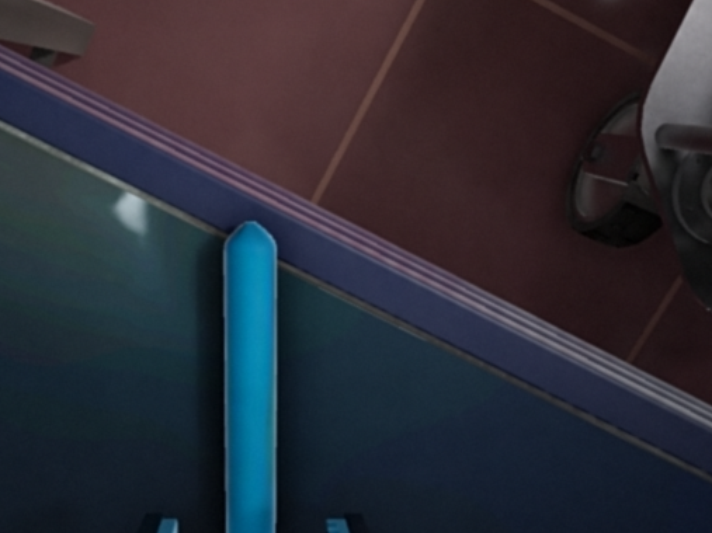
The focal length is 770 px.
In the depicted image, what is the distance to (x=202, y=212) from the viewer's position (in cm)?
17.8

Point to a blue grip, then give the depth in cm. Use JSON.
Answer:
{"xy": [254, 484], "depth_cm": 18.1}

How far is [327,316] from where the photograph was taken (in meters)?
0.19

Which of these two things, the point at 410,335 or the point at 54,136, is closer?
the point at 54,136

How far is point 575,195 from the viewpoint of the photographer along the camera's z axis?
87.0 cm

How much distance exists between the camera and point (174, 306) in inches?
7.16

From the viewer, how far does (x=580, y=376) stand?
199 millimetres

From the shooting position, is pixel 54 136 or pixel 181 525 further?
pixel 181 525

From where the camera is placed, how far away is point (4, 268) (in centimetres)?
17.5

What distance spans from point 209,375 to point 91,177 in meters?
0.06

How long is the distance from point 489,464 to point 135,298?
9.7 cm

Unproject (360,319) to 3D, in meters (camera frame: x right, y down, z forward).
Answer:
(0.000, 0.013, 0.188)

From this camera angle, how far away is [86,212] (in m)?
0.17

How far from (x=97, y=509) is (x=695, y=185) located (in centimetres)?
57.9

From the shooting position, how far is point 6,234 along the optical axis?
0.17 meters

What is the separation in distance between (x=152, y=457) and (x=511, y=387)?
0.297 feet

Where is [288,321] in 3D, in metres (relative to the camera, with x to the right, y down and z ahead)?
(-0.017, 0.013, 0.186)
